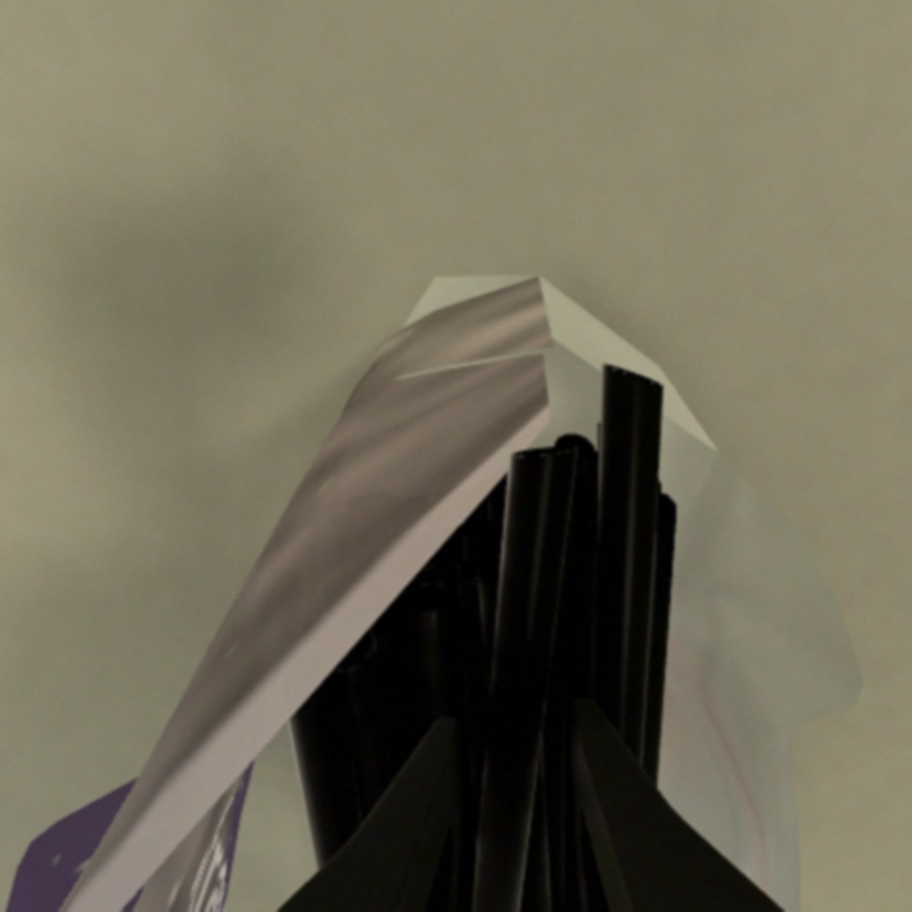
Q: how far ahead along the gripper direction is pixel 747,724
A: 3.3 cm
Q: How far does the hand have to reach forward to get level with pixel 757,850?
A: 3.4 cm
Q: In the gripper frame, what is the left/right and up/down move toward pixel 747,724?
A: right: 5.0 cm, then down: 2.9 cm
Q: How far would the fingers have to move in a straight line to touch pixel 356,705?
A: 2.7 cm
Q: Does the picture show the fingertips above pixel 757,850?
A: yes
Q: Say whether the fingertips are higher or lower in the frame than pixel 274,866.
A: higher
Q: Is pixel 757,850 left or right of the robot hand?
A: right
